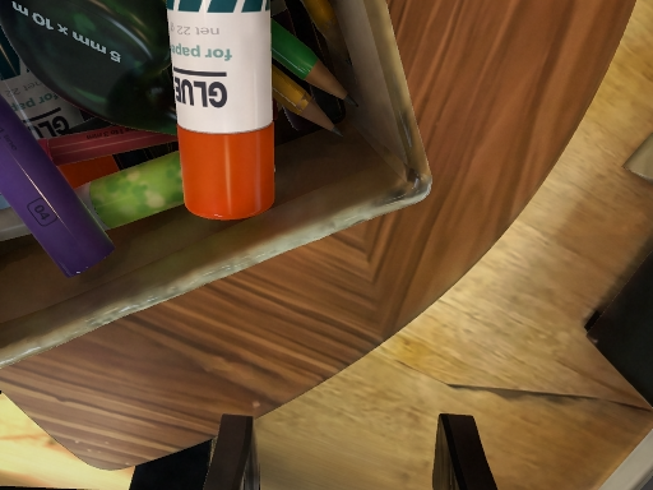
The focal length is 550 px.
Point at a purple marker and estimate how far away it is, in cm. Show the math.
Location: (33, 178)
Endpoints: (11, 206), (59, 171)
Span in the image = sqrt((59 - 11)**2 + (206 - 171)**2) = 59 px
Real span ~ 1.8 cm
Depth = focal length * real span / span in the image = 550 * 1.8 / 59 = 16.8 cm
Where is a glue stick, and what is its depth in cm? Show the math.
Location: (216, 33)
Endpoints: (172, 67), (271, 65)
Span in the image = sqrt((271 - 172)**2 + (67 - 65)**2) = 99 px
Real span ~ 2.6 cm
Depth = focal length * real span / span in the image = 550 * 2.6 / 99 = 14.4 cm
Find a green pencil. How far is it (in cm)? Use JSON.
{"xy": [299, 63], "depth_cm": 16.2}
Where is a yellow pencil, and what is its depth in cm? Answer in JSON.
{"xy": [290, 96], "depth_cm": 16.5}
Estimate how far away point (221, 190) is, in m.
0.152
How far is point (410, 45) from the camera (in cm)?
23.4
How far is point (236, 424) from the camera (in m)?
0.115
